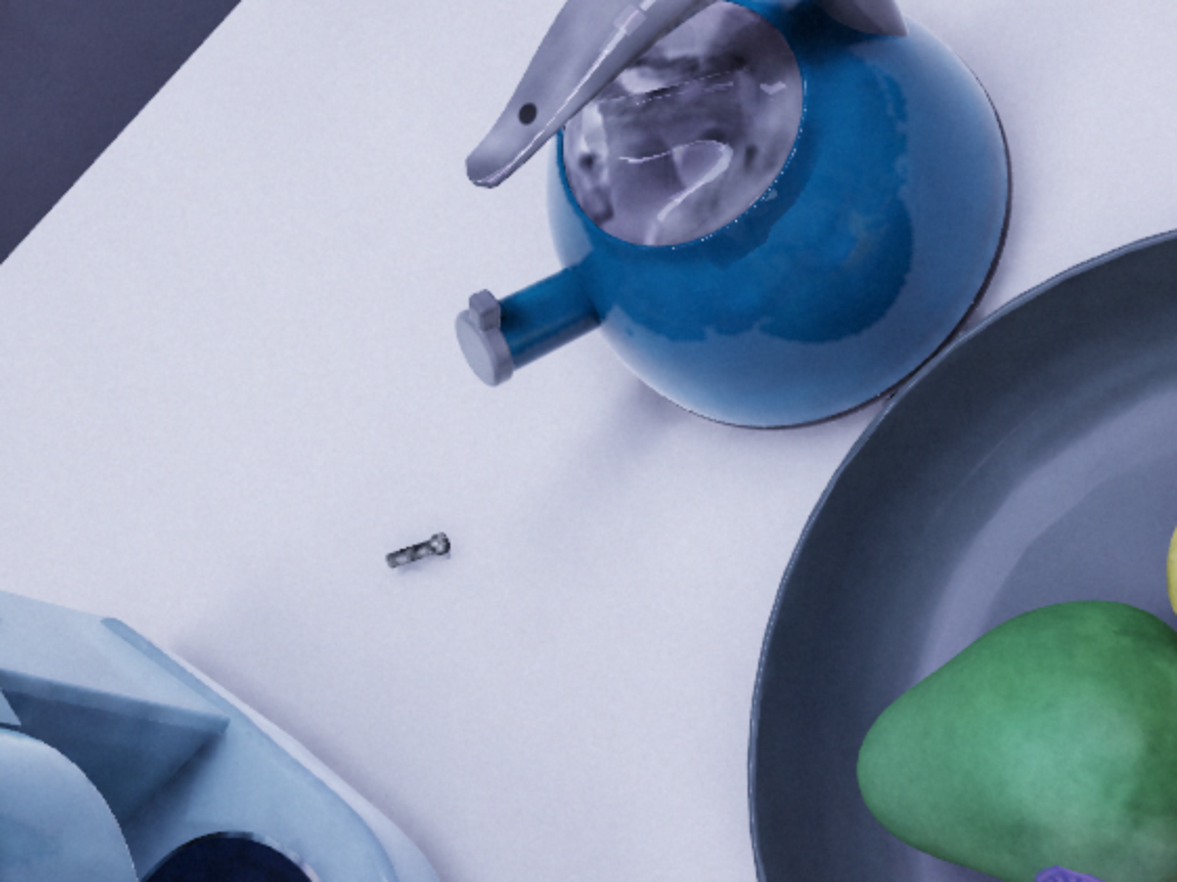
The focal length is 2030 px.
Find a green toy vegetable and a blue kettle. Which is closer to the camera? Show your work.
Green toy vegetable: pixel (1100, 711), depth: about 42.7 cm
Blue kettle: pixel (782, 346), depth: about 51.6 cm
Depths: 42.7 < 51.6
Closer: green toy vegetable
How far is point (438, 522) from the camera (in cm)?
61.2
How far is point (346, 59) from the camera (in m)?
0.684
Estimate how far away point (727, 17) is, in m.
0.513
